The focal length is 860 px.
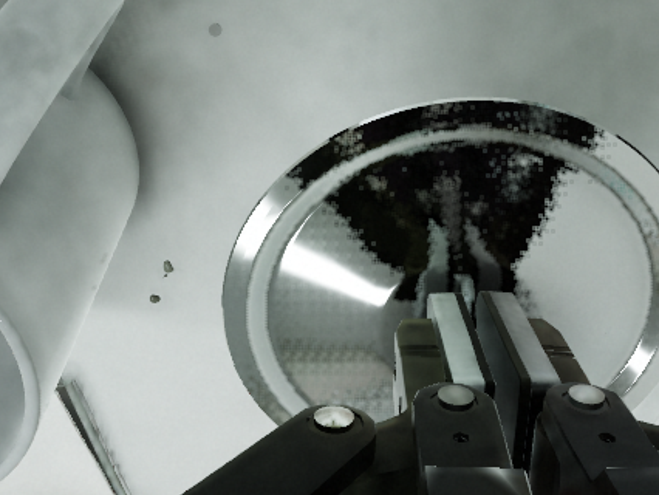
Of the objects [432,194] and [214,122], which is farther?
[214,122]

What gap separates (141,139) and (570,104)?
0.122 m

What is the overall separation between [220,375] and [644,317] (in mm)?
158

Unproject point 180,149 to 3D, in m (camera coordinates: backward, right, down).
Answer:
(-0.250, -0.043, -0.028)

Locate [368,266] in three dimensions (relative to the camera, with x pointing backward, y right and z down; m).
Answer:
(-0.170, 0.008, 0.004)

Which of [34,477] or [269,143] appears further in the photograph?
[34,477]

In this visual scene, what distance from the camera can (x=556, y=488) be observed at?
0.411ft

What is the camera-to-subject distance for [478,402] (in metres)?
0.123

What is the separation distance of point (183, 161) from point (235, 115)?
0.072 ft

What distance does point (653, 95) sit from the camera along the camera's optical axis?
0.239 meters

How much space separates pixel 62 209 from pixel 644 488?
14.0cm

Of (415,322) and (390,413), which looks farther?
(390,413)

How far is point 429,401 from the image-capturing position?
0.124m

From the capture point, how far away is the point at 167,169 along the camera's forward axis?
0.833 feet

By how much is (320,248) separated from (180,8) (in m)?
0.094

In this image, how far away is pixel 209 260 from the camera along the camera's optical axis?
10.65 inches

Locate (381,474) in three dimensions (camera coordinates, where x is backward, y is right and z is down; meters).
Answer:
(-0.117, 0.007, 0.031)

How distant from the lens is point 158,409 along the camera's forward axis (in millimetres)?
304

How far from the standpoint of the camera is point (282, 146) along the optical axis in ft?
0.817

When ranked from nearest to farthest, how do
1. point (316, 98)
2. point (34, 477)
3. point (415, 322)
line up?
point (415, 322), point (316, 98), point (34, 477)

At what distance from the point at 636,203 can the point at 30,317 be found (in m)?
0.120

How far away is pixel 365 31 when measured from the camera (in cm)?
23.1

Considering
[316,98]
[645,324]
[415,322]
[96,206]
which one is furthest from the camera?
[316,98]
